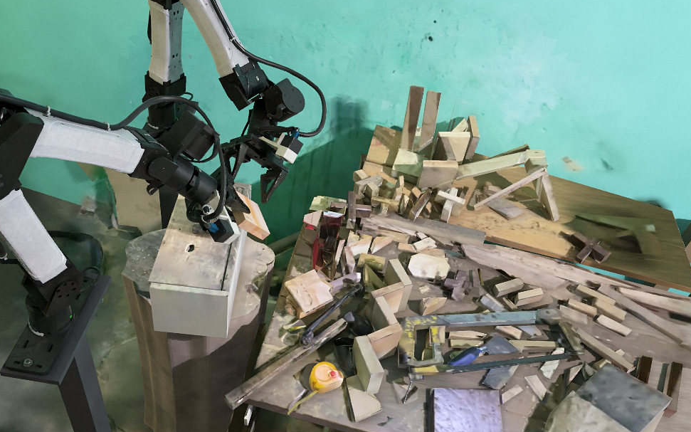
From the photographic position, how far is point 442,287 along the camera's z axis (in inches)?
54.69

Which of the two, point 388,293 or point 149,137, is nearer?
point 149,137

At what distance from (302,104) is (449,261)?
537mm

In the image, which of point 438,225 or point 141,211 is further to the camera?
point 141,211

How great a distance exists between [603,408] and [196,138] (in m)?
0.92

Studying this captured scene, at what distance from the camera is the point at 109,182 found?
216.9 cm

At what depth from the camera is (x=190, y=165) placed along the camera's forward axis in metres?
1.03

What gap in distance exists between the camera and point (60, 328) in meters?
1.01

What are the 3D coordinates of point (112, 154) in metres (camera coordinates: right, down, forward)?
(-0.340, -0.089, 0.882)

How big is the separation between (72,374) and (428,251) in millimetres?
814

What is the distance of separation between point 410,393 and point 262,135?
0.60 m

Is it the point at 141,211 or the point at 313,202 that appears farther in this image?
the point at 141,211

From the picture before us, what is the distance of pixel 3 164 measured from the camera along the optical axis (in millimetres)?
741

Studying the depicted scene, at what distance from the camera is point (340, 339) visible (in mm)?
1214

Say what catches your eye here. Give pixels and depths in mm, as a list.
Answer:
- stone slab (629,403): 1180 mm

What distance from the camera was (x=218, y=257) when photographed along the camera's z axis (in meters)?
1.21

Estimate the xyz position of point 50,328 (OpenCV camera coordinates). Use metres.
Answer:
(-0.489, 0.187, 1.000)

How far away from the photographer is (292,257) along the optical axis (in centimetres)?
139.8
